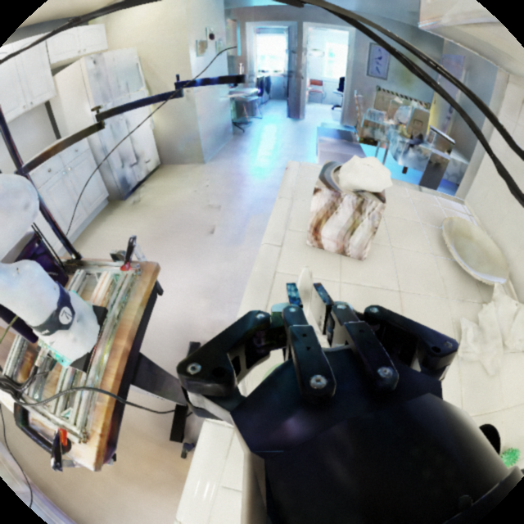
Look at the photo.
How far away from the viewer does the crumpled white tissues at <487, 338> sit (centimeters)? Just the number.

26.2

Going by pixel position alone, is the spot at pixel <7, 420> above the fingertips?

no

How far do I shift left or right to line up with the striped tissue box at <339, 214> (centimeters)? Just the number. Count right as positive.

9.7

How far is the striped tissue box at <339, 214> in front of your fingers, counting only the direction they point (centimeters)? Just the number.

20.4

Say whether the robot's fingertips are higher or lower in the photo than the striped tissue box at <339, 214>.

lower

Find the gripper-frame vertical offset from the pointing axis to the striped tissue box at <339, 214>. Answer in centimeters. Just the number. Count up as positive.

3.9

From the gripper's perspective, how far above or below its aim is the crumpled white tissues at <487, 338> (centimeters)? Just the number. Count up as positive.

-13.5

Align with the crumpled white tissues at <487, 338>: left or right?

right

